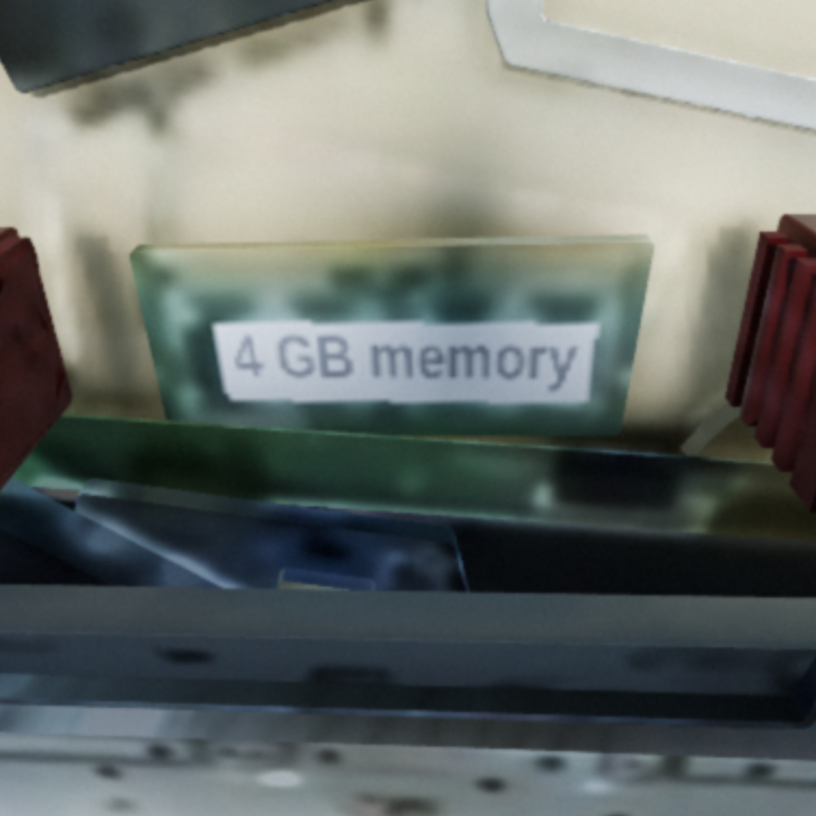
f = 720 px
how far away is the green ram stick from the camera in this shot
(Unit: centimeters)
9.6
What's the end-to-end length of the green ram stick (centimeters)?
6.7
